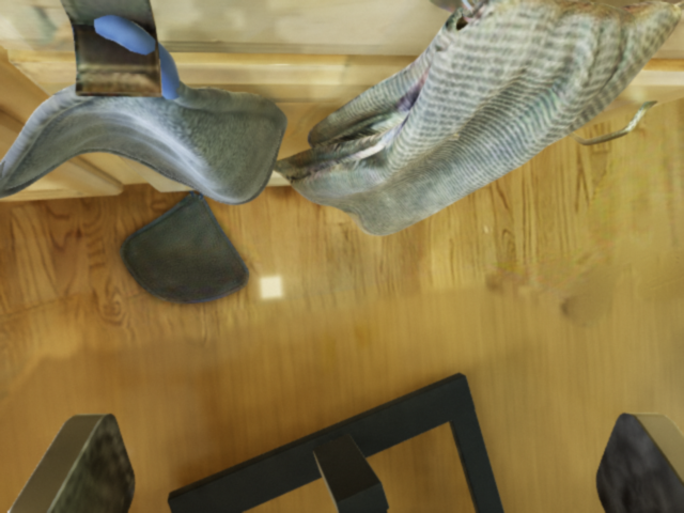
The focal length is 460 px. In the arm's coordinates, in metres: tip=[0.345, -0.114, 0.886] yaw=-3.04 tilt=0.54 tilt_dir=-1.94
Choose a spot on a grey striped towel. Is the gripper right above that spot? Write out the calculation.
Grey striped towel: pixel (521, 71)
Going straight down, the gripper lands at: (232, 255)
Error right in the picture ~ 0.090 m
Error up in the picture ~ 0.099 m
Picture right, in the arm's axes = (cos(yaw), sin(yaw)) = (cos(-3.04), sin(-3.04)) = (-0.995, -0.101)
Picture up, in the arm's axes = (-sin(yaw), cos(yaw)) = (0.101, -0.995)
Move = error right * picture right + error up * picture up = 0.090 * (-0.995, -0.101) + 0.099 * (0.101, -0.995) = (-0.080, -0.108) m
Target = tip + move = (0.345, -0.114) + (-0.080, -0.108) = (0.265, -0.222) m
Distance to move = sqrt((-0.080)**2 + (-0.108)**2) = 0.134 m
Lined up (within 0.02 m)? 0.134 >= 0.02, so no
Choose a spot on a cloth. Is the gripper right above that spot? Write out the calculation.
Cloth: pixel (229, 160)
Going straight down, the gripper lands at: (232, 255)
Error right in the picture ~ -0.022 m
Error up in the picture ~ 0.079 m
Picture right, in the arm's axes = (cos(yaw), sin(yaw)) = (cos(-3.04), sin(-3.04)) = (-0.995, -0.101)
Picture up, in the arm's axes = (-sin(yaw), cos(yaw)) = (0.101, -0.995)
Move = error right * picture right + error up * picture up = -0.022 * (-0.995, -0.101) + 0.079 * (0.101, -0.995) = (0.030, -0.076) m
Target = tip + move = (0.345, -0.114) + (0.030, -0.076) = (0.375, -0.190) m
Distance to move = sqrt(0.030**2 + (-0.076)**2) = 0.082 m
Lined up (within 0.02 m)? 0.082 >= 0.02, so no
